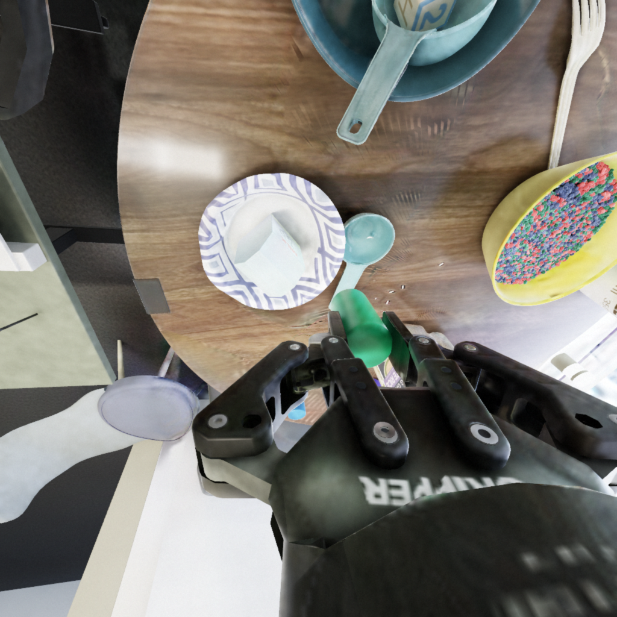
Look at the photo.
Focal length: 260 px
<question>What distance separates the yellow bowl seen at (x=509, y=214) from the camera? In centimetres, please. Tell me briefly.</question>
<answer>Looks like 27.8 centimeters.</answer>
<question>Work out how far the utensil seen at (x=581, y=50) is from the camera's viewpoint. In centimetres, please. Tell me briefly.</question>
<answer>I'd estimate 22.6 centimeters.</answer>
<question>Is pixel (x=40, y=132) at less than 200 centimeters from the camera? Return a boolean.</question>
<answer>True</answer>
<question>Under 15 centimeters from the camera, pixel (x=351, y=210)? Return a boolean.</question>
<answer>False</answer>
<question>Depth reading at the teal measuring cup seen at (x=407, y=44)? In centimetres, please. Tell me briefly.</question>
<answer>Roughly 16.6 centimeters.</answer>
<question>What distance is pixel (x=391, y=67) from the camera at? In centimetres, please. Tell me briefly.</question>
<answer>It's roughly 16.9 centimeters from the lens.</answer>
